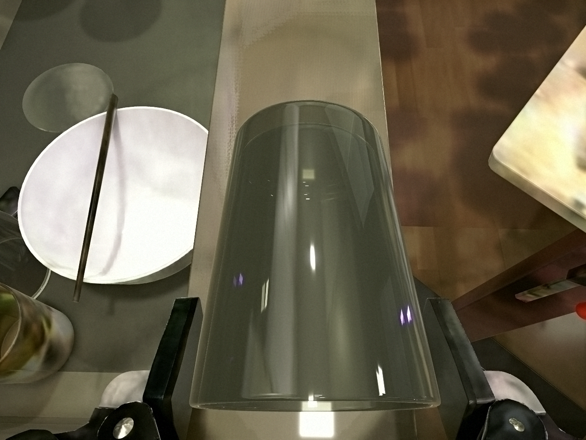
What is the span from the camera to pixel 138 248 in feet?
1.33

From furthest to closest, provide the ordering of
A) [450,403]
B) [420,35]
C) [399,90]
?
1. [420,35]
2. [399,90]
3. [450,403]

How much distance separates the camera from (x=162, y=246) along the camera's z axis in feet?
1.33

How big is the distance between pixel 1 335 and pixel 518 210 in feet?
4.25

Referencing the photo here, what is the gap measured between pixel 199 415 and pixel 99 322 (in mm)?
274

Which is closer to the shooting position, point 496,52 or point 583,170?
point 583,170

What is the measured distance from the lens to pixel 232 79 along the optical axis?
221 millimetres

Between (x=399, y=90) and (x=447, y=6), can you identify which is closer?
(x=399, y=90)

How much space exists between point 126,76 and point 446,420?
0.53 meters

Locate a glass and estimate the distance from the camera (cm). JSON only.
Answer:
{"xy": [333, 264], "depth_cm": 10.9}

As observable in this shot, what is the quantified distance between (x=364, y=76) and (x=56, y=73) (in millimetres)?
456

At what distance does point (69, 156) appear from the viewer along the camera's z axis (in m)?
0.36

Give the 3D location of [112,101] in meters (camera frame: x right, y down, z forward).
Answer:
(-0.163, -0.107, 0.356)

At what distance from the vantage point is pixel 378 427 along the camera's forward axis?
0.15 meters

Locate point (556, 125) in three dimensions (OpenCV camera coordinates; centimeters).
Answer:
(29.9, -10.7, 44.7)

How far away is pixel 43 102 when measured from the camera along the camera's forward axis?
0.49 m

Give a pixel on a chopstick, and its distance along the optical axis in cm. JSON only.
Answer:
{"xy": [102, 154], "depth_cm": 33.4}

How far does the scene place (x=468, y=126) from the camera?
4.409 feet

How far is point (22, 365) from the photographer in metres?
0.30
